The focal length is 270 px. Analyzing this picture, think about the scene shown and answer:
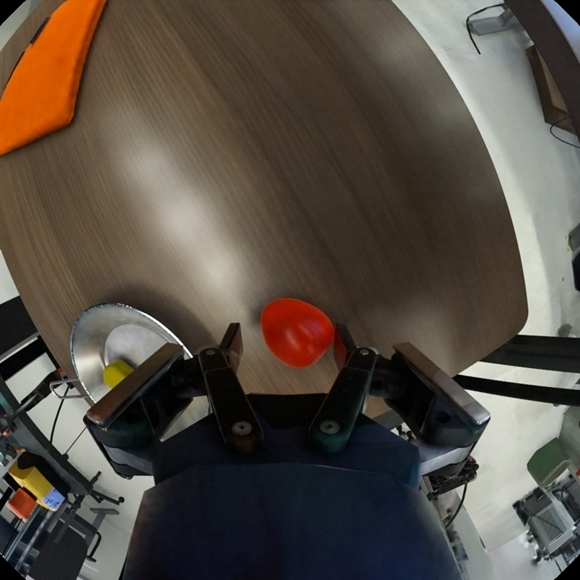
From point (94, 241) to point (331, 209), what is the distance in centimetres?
18.3

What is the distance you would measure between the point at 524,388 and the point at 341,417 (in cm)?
17.9

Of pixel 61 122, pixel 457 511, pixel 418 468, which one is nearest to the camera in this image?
pixel 418 468

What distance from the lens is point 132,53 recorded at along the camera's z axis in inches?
5.08

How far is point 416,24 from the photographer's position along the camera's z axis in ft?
1.950

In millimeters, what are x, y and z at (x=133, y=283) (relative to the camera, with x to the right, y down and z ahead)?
(-120, -5, 184)

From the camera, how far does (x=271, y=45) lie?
131 millimetres

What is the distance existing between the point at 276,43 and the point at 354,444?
0.740ft

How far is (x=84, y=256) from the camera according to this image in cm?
17.8

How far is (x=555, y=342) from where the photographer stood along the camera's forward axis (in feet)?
0.488

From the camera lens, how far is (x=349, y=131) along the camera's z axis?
0.149 meters

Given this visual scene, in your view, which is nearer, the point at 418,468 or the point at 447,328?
the point at 418,468

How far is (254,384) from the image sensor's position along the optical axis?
0.673ft

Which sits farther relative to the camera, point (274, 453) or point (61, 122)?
point (61, 122)

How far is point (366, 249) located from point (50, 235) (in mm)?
269

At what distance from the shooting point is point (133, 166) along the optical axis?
6.22 inches

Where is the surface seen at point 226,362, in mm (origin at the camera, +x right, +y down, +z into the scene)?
(-28, 32, 114)
